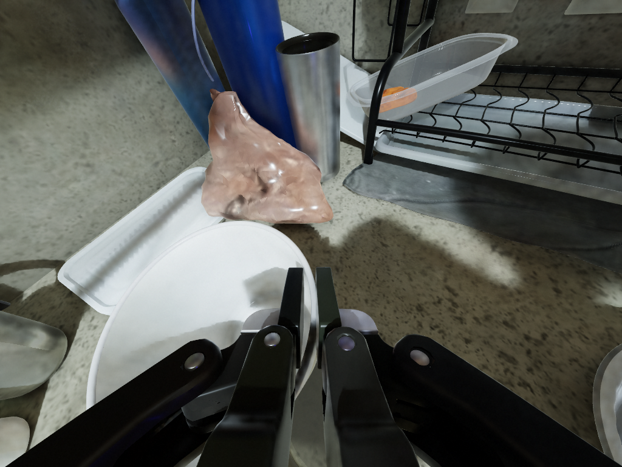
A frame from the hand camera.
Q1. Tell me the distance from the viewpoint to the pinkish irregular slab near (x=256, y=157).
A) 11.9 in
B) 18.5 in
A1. A) 11.9 in

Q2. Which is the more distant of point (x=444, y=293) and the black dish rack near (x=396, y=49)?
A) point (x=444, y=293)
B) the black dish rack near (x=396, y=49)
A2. B) the black dish rack near (x=396, y=49)

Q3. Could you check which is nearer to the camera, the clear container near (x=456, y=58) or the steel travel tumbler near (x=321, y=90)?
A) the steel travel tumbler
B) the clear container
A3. A) the steel travel tumbler

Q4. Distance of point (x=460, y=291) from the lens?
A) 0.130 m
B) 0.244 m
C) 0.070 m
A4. B) 0.244 m

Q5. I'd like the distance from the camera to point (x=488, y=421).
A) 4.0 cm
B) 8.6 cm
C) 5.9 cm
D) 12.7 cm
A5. A) 4.0 cm

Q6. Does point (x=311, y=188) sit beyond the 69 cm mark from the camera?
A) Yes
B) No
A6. B) No

